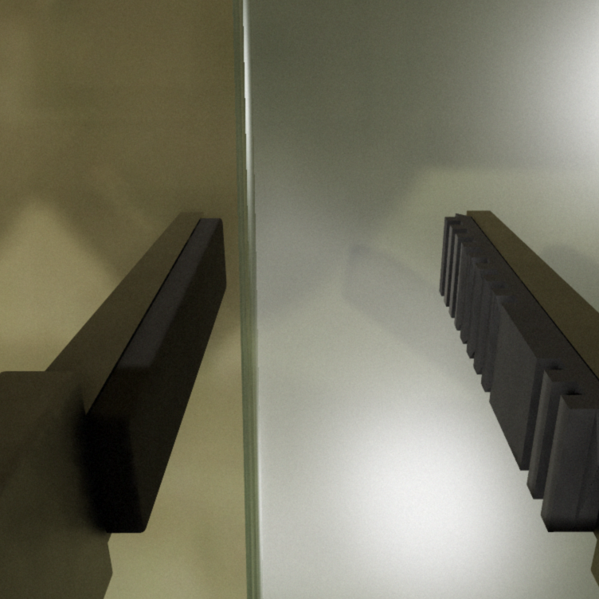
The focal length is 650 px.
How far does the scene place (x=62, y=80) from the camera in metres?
0.140

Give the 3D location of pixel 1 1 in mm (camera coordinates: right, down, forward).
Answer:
(-63, -63, 139)

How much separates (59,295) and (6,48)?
0.175 ft

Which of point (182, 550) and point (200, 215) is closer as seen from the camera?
point (200, 215)

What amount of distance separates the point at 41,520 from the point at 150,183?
0.110 m

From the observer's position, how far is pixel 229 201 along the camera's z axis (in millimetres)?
142

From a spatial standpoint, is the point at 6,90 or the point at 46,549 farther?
the point at 6,90

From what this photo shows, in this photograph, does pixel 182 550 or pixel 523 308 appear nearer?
pixel 523 308

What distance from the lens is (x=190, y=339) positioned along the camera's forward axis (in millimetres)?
73

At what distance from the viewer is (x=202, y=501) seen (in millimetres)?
151

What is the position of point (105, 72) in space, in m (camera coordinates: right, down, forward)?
(-0.041, -0.048, 0.140)

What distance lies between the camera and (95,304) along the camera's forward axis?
14.6 centimetres

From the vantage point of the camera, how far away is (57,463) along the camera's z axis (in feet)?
0.143

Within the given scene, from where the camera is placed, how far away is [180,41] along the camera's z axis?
13.8 cm

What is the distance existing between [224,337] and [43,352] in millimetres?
41

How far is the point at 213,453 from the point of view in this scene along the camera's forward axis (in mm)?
149

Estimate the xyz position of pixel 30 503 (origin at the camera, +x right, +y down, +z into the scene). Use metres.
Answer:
(-0.016, 0.012, 0.039)

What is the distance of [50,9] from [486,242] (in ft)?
0.354

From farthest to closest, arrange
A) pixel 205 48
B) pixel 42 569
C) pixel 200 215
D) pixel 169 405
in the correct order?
pixel 205 48
pixel 200 215
pixel 169 405
pixel 42 569

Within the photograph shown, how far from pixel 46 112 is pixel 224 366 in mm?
67

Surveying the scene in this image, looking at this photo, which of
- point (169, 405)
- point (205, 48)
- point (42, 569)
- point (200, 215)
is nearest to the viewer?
point (42, 569)

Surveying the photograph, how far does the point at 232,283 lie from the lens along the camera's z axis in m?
0.144
